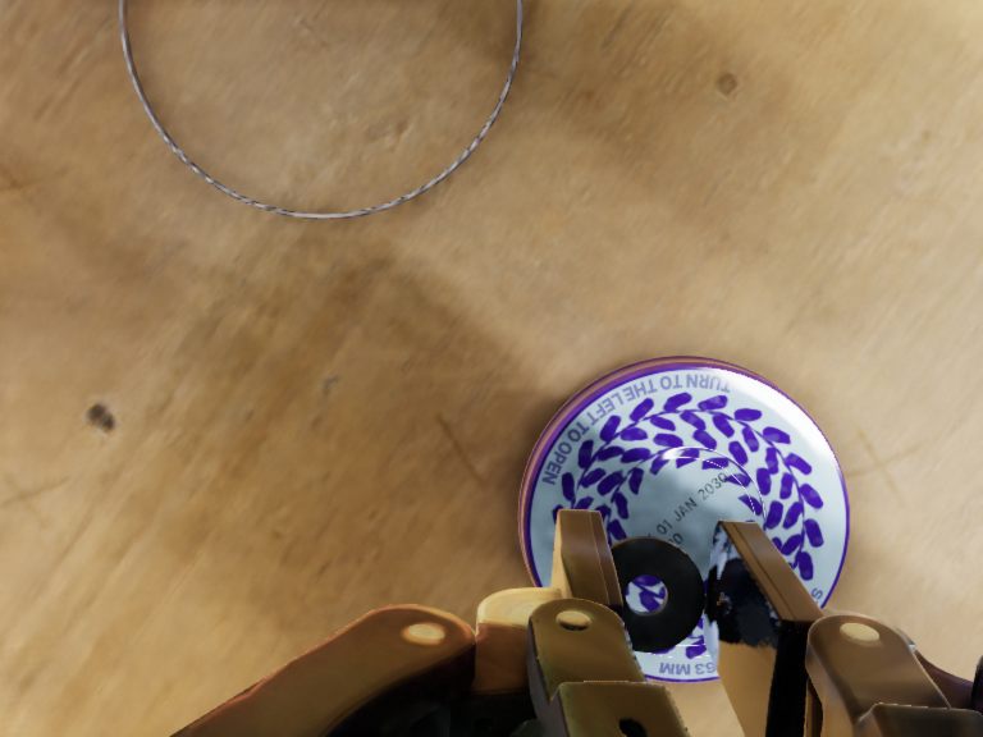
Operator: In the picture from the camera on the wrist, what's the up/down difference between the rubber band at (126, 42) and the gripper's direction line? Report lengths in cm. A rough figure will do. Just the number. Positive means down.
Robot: -9
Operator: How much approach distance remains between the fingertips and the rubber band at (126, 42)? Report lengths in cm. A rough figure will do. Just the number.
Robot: 5
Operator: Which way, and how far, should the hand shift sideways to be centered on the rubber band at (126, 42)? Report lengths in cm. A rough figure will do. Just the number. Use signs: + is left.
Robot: +10
